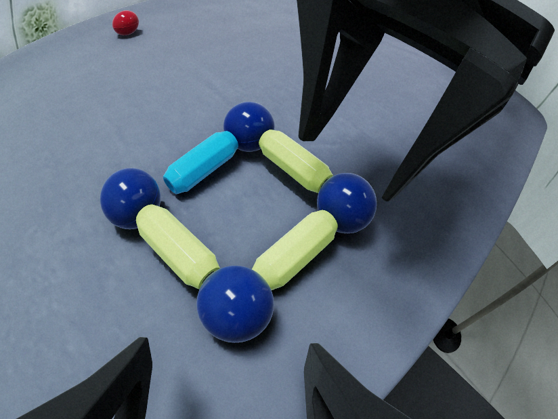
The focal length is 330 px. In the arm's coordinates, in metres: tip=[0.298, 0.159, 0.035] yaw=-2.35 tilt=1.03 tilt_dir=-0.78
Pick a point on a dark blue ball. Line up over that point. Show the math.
Dark blue ball: at (222, 303)
Where the gripper would land: (228, 376)
Gap right in the picture ≈ -0.003 m
Gap up in the picture ≈ 0.023 m
Picture right, in the arm's axes = (cos(yaw), sin(yaw)) = (cos(-2.35), sin(-2.35)) = (-0.703, -0.711)
Picture up, in the arm's axes = (-sin(yaw), cos(yaw)) = (0.711, -0.703)
Move = gap right × picture right + gap up × picture up = -0.003 × (-0.703, -0.711) + 0.023 × (0.711, -0.703) = (0.018, -0.014) m
New position = tip + move = (0.298, 0.159) + (0.018, -0.014) = (0.316, 0.145) m
Distance to move = √(0.018² + (-0.014)²) = 0.023 m
Already lined up (within 0.02 m)? 0.023 ≥ 0.02, so no
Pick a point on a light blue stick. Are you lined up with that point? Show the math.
Light blue stick: at (218, 150)
Where the gripper would land: (228, 376)
Gap right in the picture ≈ -0.011 m
Gap up in the picture ≈ 0.127 m
Picture right, in the arm's axes = (cos(yaw), sin(yaw)) = (cos(-2.35), sin(-2.35)) = (-0.703, -0.711)
Picture up, in the arm's axes = (-sin(yaw), cos(yaw)) = (0.711, -0.703)
Move = gap right × picture right + gap up × picture up = -0.011 × (-0.703, -0.711) + 0.127 × (0.711, -0.703) = (0.098, -0.081) m
New position = tip + move = (0.298, 0.159) + (0.098, -0.081) = (0.396, 0.078) m
Distance to move = √(0.098² + (-0.081)²) = 0.127 m
Lined up (within 0.02 m)? 0.127 ≥ 0.02, so no
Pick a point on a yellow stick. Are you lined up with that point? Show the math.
Yellow stick: at (301, 253)
Where the gripper would land: (228, 376)
Gap right in the picture ≈ 0.033 m
Gap up in the picture ≈ 0.056 m
Picture right, in the arm's axes = (cos(yaw), sin(yaw)) = (cos(-2.35), sin(-2.35)) = (-0.703, -0.711)
Picture up, in the arm's axes = (-sin(yaw), cos(yaw)) = (0.711, -0.703)
Move = gap right × picture right + gap up × picture up = 0.033 × (-0.703, -0.711) + 0.056 × (0.711, -0.703) = (0.017, -0.063) m
New position = tip + move = (0.298, 0.159) + (0.017, -0.063) = (0.315, 0.096) m
Distance to move = √(0.017² + (-0.063)²) = 0.065 m
Lined up (within 0.02 m)? 0.065 ≥ 0.02, so no
